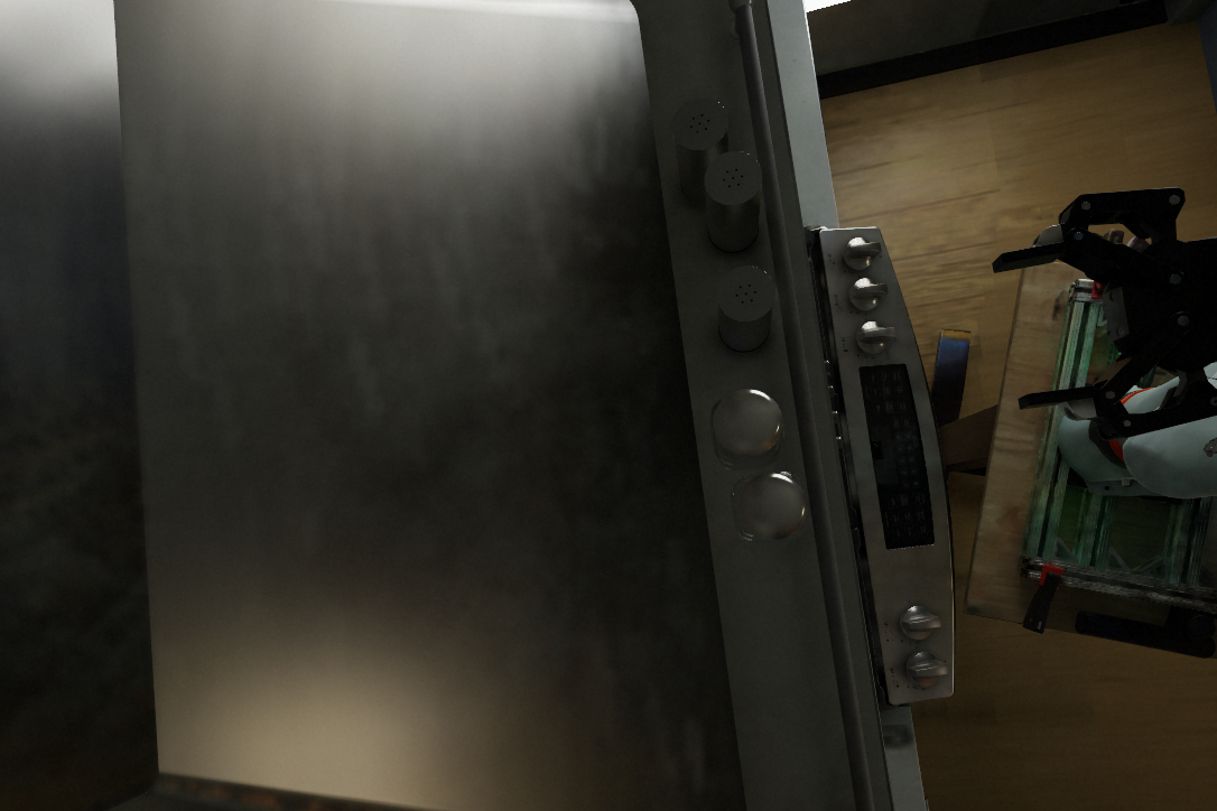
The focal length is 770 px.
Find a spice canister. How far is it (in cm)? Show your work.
Position in the image: (746, 301)
Edge pixels: (718, 309), (772, 309)
Size in the image = 772 - 718 = 54 px
Physical size ≈ 2.9 cm
Depth = focal length × physical size / size in the image = 770 × 2.9 / 54 = 41.4 cm
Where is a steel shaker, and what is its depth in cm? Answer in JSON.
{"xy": [736, 175], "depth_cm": 43.4}
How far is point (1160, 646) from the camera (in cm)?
121.7
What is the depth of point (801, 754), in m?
0.477
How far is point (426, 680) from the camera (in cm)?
31.1
